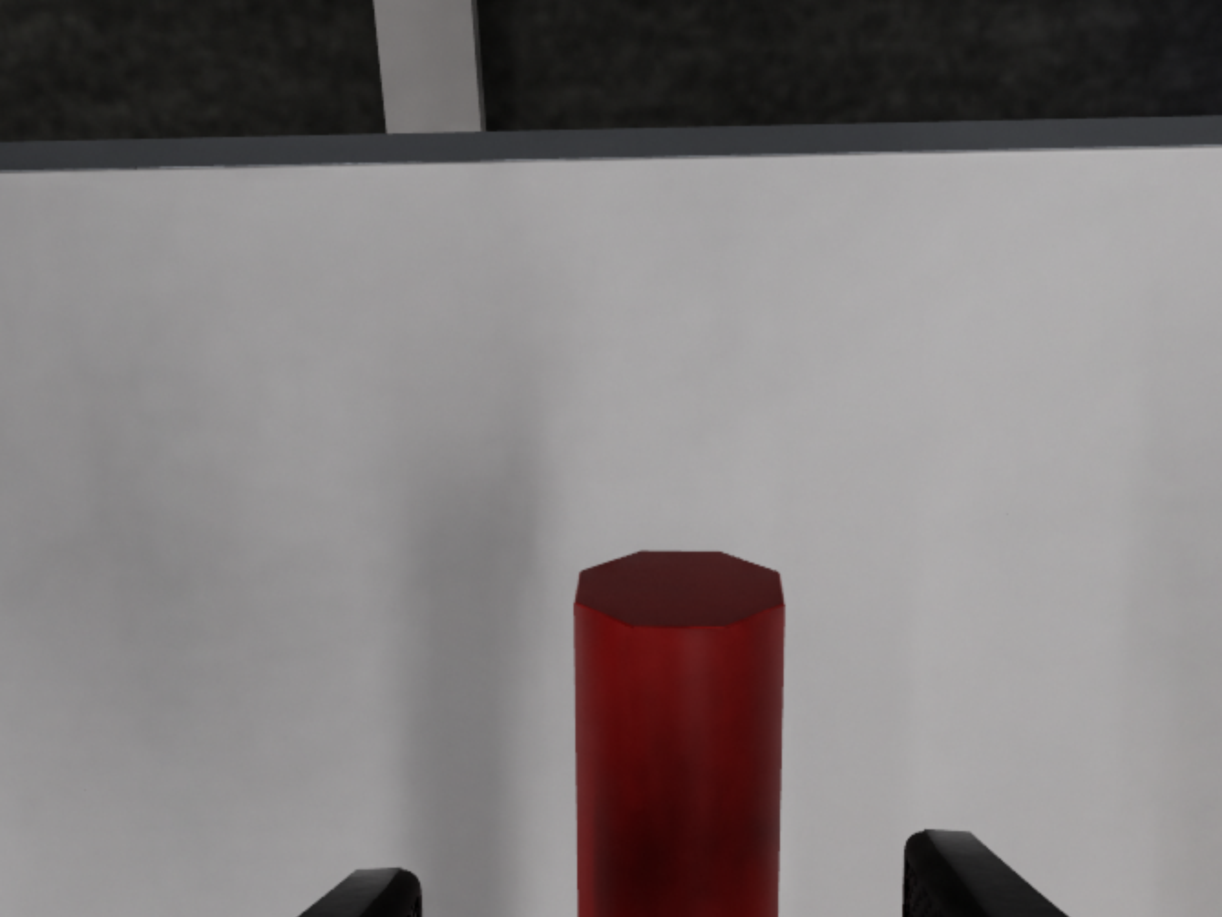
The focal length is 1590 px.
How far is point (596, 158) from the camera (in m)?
0.243
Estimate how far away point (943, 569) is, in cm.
27.1
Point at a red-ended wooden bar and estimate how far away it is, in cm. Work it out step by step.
Location: (674, 669)
Edges: (577, 821), (779, 821)
Apparent span = 779 - 577 = 202 px
Physical span: about 2.2 cm
Distance from the camera = focal length * physical span / apparent span = 1590 * 2.2 / 202 = 17.3 cm
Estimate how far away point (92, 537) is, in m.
0.271
